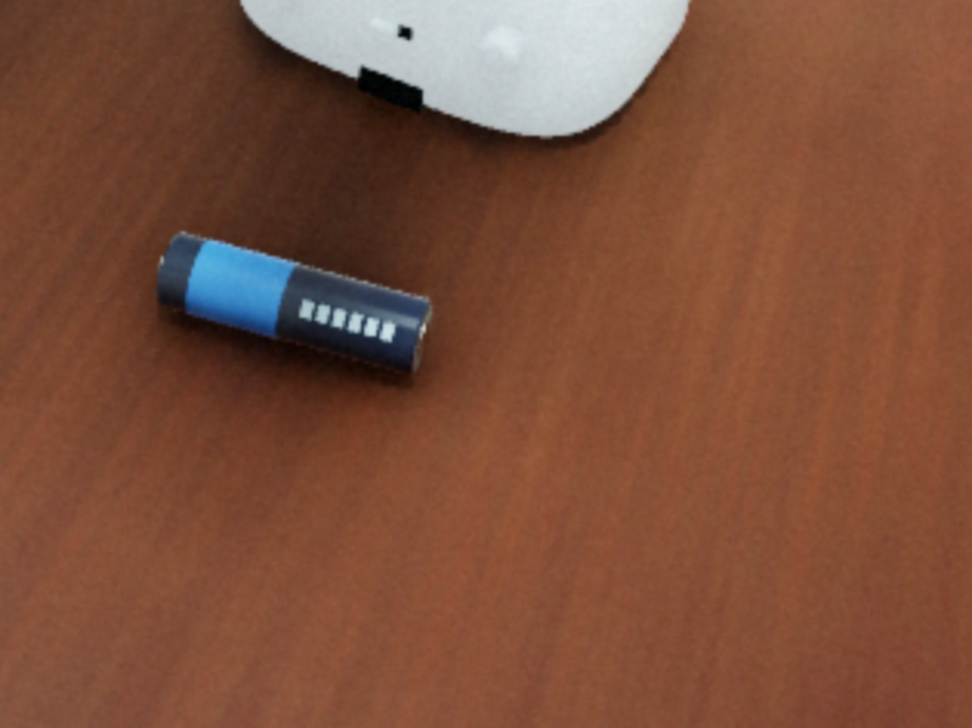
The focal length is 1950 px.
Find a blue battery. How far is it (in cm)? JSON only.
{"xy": [217, 291], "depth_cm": 34.7}
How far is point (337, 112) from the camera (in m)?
0.41
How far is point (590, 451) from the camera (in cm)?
34.1
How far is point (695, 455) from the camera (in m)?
0.34
